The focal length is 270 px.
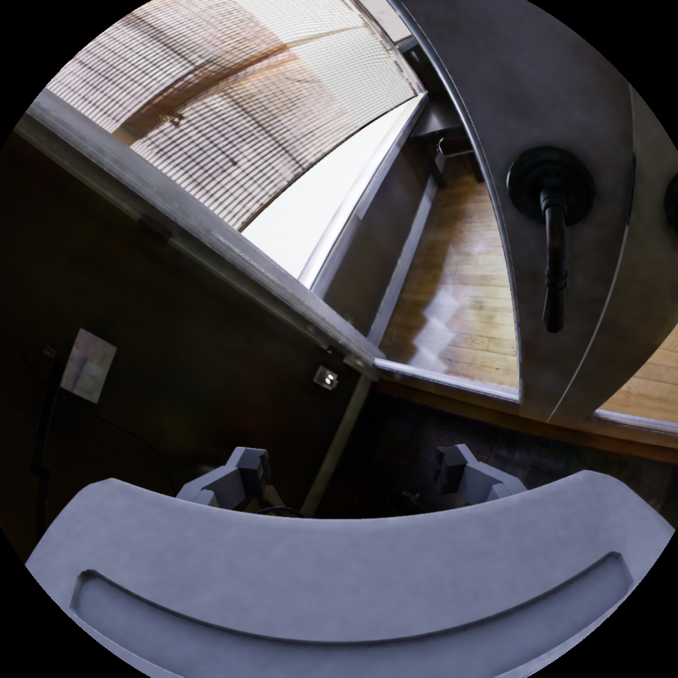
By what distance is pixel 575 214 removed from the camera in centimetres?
12.1

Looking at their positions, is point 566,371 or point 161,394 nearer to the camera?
point 566,371

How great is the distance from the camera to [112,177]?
33.0cm

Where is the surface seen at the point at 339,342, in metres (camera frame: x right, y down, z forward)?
(0.003, 0.012, 0.866)

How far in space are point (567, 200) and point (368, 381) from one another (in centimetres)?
116.6

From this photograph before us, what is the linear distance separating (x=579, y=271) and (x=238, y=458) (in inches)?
11.56

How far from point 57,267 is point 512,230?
0.831 m

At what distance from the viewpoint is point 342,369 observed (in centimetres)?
111.8

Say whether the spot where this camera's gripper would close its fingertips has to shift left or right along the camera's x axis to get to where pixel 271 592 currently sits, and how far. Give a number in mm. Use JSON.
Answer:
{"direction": "left", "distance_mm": 21}

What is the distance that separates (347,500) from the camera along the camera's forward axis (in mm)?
1054

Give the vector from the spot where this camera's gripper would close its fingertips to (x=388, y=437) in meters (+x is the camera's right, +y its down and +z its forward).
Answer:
(0.210, 0.369, 0.975)

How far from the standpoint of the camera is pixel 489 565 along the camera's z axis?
0.135 ft

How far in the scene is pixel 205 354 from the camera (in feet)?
2.274

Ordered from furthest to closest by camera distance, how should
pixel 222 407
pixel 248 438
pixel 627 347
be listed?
pixel 248 438 > pixel 222 407 > pixel 627 347

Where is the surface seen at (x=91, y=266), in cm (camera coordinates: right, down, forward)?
(-59.2, -17.4, 42.8)

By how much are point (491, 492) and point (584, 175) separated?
0.609 feet

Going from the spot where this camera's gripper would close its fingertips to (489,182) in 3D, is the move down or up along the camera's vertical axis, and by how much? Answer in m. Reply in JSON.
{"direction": "up", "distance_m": 0.175}

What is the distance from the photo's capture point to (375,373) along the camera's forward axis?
1.151m

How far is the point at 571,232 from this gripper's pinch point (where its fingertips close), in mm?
229

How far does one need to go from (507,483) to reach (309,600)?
8.1cm

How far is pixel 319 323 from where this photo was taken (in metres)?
0.778

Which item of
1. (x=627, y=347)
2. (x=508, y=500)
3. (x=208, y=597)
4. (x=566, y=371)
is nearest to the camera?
(x=208, y=597)

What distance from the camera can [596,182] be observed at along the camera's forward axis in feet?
0.308

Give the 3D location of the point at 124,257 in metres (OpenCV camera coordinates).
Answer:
(-0.528, -0.202, 0.488)

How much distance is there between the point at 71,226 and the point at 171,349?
0.431 metres

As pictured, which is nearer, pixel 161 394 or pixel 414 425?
pixel 161 394

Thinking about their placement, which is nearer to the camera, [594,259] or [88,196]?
[594,259]
